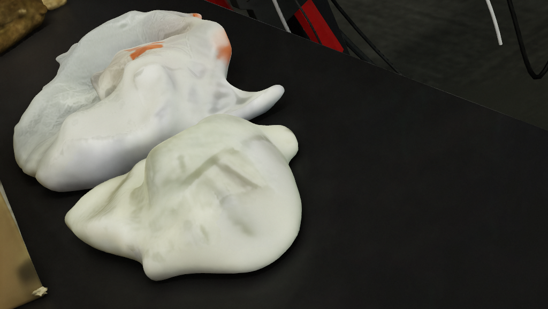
distance camera to the crumpled cloth at x=211, y=171:
129cm.
Euclidean distance the crumpled cloth at x=211, y=171 to point x=427, y=185:
18cm.
foreground pick, point x=463, y=88 vs point x=44, y=119:
Point x=44, y=119.
point x=427, y=185 depth from viewpoint:
128cm.
point x=96, y=286 depth estimate:
131cm.
